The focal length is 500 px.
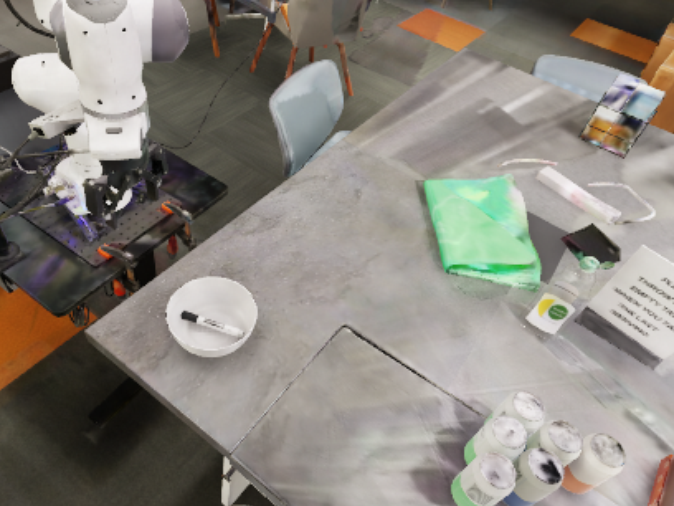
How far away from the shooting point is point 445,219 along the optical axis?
4.294 feet

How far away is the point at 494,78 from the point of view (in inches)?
77.00

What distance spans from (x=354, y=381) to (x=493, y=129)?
42.59 inches

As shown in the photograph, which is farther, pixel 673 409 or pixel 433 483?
pixel 673 409

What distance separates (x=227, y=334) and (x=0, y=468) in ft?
4.070

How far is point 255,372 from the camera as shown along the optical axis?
0.944 meters

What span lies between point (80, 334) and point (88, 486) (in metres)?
0.624

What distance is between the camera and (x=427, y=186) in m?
1.404

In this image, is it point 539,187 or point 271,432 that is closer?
point 271,432

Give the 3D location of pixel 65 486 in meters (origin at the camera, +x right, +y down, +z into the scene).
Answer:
(-0.913, 0.786, 1.595)

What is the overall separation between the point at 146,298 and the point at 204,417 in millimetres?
293

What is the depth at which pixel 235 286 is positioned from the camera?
39.49 inches

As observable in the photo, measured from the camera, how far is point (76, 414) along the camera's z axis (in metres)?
1.762

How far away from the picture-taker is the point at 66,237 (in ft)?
3.978

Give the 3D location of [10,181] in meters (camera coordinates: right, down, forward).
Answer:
(-0.889, -0.194, 1.298)

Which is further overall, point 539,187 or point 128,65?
point 539,187

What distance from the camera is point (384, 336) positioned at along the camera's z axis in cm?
105.7
